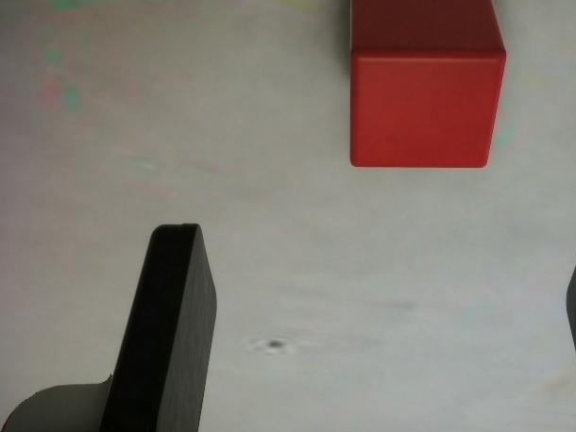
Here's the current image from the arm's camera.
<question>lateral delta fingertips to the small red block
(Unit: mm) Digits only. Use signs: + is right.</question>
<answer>+2</answer>
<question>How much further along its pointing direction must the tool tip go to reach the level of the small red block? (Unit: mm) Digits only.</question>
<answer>30</answer>
